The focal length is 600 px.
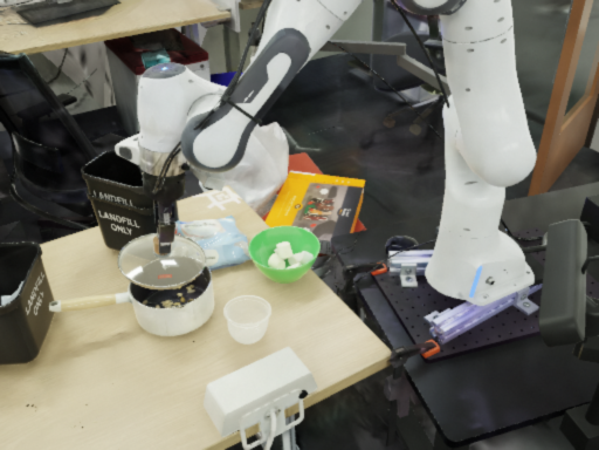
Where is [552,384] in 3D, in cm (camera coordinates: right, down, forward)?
(46.9, 29.6, 111.1)

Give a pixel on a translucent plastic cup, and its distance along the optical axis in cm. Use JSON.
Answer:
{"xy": [241, 315], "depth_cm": 120.3}

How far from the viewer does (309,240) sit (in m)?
1.356

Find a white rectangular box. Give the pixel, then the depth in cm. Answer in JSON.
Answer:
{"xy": [264, 396], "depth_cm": 100.1}

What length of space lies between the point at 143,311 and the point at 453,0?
775 mm

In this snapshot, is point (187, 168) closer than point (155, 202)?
Yes

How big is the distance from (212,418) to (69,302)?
36.8cm

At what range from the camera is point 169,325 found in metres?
1.165

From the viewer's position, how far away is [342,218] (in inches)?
69.59

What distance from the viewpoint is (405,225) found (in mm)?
1524

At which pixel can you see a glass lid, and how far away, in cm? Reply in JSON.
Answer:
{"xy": [145, 271], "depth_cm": 112.5}

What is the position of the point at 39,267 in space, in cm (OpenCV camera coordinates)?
(-50.2, 8.2, 115.8)

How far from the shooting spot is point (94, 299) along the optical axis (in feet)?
3.813

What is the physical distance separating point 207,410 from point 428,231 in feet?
2.429

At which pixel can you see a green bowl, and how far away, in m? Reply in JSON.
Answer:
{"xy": [262, 243], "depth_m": 1.362}

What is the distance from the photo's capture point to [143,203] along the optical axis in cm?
126.8

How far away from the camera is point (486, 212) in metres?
1.107

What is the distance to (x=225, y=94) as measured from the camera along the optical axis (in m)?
0.884

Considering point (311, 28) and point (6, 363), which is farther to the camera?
point (6, 363)

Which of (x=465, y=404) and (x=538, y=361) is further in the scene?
(x=538, y=361)

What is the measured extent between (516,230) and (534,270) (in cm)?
23.8

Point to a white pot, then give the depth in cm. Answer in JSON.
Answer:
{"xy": [163, 315], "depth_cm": 115.1}
